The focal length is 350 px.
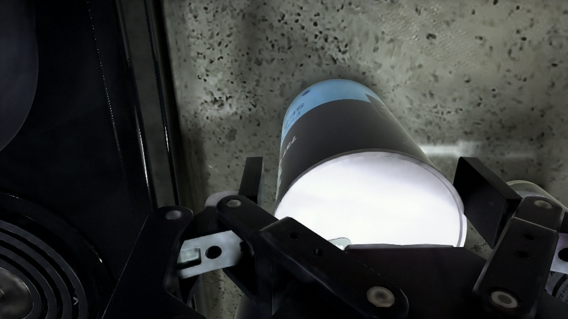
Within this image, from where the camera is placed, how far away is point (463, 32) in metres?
0.249

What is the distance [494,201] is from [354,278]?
0.262ft

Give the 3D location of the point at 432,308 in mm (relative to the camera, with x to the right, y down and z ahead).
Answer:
(33, 33, 79)

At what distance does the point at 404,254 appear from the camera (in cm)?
9.6

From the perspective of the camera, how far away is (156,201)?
9.77 inches

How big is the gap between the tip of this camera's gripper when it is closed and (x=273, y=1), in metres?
0.138

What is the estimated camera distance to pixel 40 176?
0.251 meters

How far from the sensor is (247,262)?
12.2cm

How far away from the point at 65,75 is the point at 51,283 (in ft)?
0.552

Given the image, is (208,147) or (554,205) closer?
(554,205)

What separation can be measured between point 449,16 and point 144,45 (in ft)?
0.677

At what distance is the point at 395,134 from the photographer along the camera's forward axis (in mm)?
167

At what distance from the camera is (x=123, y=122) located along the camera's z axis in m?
0.222

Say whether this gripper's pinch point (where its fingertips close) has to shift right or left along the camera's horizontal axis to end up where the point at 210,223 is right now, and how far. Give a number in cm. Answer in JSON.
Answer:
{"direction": "left", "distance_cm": 5.8}

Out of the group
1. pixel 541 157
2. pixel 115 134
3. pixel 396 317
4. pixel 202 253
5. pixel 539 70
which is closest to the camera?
pixel 396 317

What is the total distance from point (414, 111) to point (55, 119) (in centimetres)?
25.5

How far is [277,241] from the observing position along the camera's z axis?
9.0 centimetres

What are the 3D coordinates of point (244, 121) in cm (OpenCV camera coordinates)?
(-3.2, -3.0, 28.1)

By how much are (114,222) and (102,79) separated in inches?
4.36

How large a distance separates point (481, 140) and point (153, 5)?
0.268 m

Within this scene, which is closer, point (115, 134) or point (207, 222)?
point (207, 222)

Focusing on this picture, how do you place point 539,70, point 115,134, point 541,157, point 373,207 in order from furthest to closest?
point 541,157
point 539,70
point 115,134
point 373,207

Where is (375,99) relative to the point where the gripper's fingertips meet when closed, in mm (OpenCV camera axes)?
(26, -41, 60)

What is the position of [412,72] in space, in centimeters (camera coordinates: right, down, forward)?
(9.5, -6.4, 26.1)

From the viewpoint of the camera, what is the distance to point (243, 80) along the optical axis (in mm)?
267

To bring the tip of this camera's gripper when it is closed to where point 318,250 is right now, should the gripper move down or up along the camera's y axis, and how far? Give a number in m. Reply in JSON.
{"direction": "down", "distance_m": 0.021}

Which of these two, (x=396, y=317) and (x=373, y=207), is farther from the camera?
(x=373, y=207)
